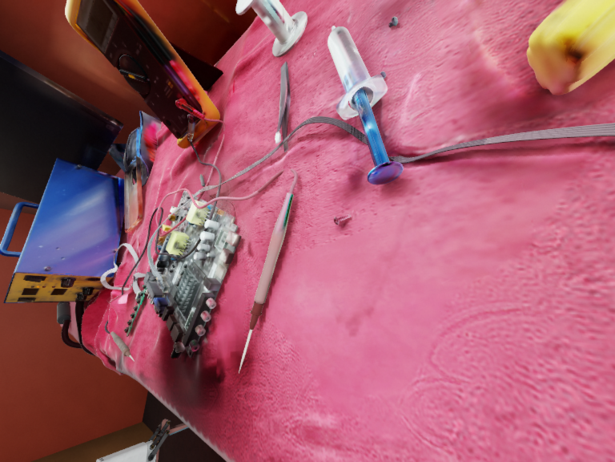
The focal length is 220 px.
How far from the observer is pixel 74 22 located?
264mm

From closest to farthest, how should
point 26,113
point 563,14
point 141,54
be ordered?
point 563,14, point 141,54, point 26,113

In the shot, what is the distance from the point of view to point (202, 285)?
0.787 feet

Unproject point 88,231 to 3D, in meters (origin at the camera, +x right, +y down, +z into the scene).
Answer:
(-0.434, 0.001, 0.435)

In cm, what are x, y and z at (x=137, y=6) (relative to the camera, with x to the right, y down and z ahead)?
(-19.6, -25.9, 25.3)

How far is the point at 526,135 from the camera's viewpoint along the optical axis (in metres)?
0.10

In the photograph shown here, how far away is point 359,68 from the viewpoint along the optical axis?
5.96 inches

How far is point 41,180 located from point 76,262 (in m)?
0.46

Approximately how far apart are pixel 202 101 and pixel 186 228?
17.4 cm

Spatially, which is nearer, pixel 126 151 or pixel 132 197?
pixel 132 197

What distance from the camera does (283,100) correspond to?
0.22m

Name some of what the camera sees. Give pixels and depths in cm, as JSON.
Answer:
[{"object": "thin grey ribbon cable", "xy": [607, 128], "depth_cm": 8.2}, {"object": "yellow multimeter", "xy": [129, 48], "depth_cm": 26.6}, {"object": "translucent phone case", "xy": [134, 191], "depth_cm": 49.9}, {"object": "syringe", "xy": [357, 83], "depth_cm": 14.4}]

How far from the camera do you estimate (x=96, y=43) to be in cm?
27.5

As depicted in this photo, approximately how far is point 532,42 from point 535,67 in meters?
0.01

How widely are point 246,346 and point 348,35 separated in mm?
256

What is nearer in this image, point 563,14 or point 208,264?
point 563,14

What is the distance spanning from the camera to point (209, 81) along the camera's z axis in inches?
14.55

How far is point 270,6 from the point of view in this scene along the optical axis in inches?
8.77
